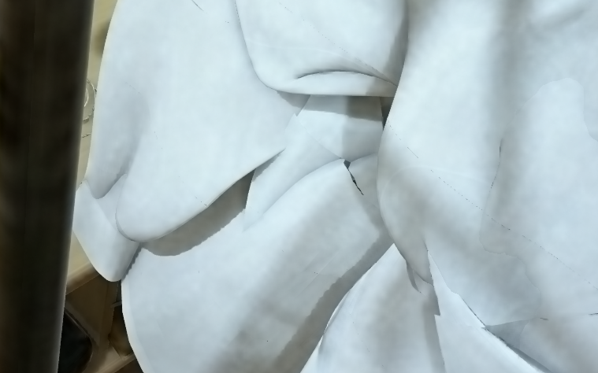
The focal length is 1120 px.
Which is the closer of the two, pixel (9, 131) or pixel (54, 352)? Format: JSON
=> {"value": "pixel (9, 131)"}
Are the camera and pixel (503, 9) separated by more than 30 cm? Format: JSON
=> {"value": true}
What distance is pixel (331, 282) from the camera at in cm? Roughly is fine. Format: JSON
=> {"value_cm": 76}
In this picture, how far from the camera is pixel (570, 63) in cm? Roughly is fine. Format: JSON
=> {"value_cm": 51}
Now determine: pixel (555, 67) or pixel (410, 326), which is farther from the camera? Format: JSON
=> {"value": "pixel (410, 326)"}
Please compute the straight-line distance between pixel (410, 326) and pixel (331, 282). In cm, please. Roughly is fine. Format: JSON
=> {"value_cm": 10}
Distance, pixel (9, 131) to pixel (503, 9) in cm? Roughly is fine. Format: JSON
=> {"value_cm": 31}
